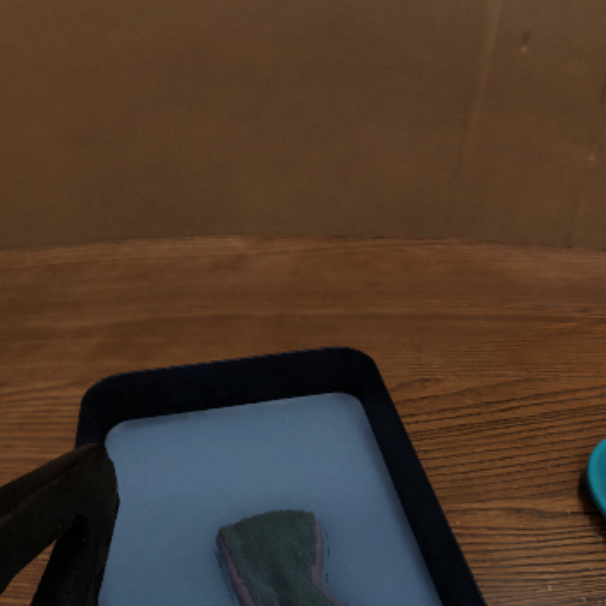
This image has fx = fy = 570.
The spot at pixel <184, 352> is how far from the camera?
440mm
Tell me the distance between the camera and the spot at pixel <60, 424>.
371mm
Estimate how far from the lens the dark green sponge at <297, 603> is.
225mm
